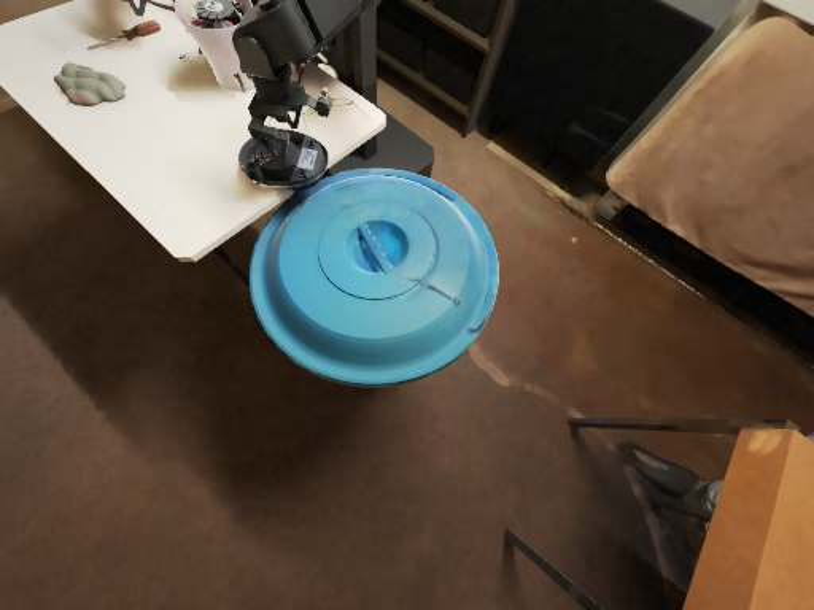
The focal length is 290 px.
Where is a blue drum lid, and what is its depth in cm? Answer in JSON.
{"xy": [371, 307], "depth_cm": 58.0}
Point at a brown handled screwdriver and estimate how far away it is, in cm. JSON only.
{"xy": [140, 29], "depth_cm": 76.8}
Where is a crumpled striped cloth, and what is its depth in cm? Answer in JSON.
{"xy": [77, 83], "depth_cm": 66.9}
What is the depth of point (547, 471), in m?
1.272
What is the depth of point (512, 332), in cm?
149.0
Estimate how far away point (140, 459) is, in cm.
113.7
